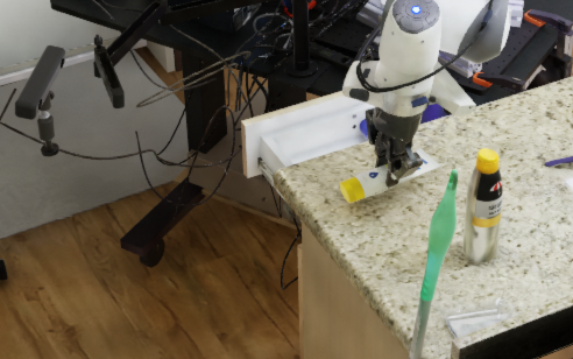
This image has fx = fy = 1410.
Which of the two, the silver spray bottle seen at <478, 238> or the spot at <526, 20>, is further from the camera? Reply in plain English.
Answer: The spot at <526, 20> is more distant.
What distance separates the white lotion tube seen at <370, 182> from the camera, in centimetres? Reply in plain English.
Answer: Somewhere near 226 cm.
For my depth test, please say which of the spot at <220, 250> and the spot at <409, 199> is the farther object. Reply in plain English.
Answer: My answer is the spot at <220, 250>.
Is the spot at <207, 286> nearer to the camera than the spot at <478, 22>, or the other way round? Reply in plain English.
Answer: Looks like the spot at <478, 22>.
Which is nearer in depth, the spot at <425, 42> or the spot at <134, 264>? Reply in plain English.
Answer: the spot at <425, 42>
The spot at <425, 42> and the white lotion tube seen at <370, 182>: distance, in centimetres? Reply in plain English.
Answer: Roughly 32 cm.
